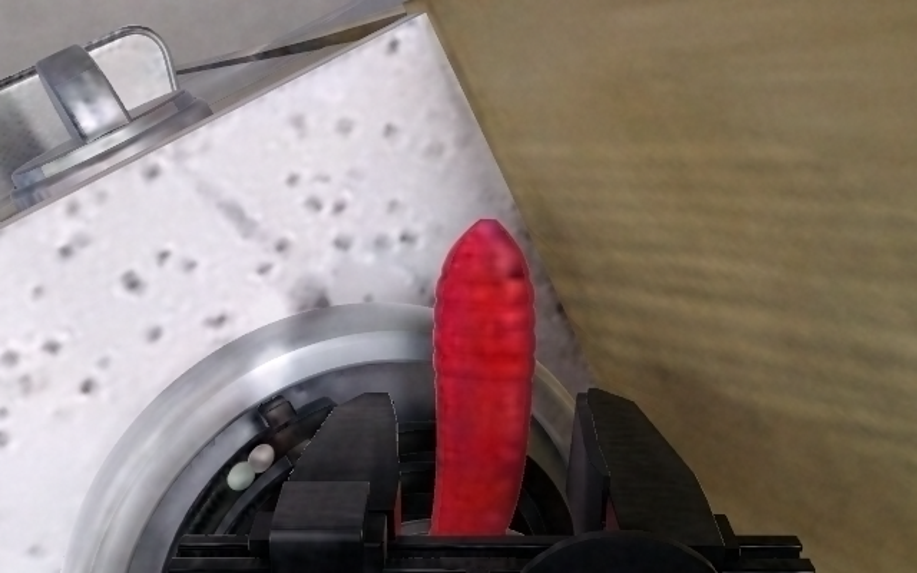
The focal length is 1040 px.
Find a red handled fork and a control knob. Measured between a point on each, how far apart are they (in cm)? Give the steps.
Red handled fork: at (492, 368), depth: about 20.2 cm
Control knob: at (88, 128), depth: about 24.5 cm
Difference across the image: about 10.8 cm
Depth difference = 24.5 - 20.2 = 4.3 cm
Straight-line distance = sqrt(difference across the image^2 + depth difference^2) = sqrt(10.8^2 + 4.3^2) = 11.6 cm
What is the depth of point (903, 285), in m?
0.144
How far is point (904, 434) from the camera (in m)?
0.162
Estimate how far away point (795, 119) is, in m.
0.144
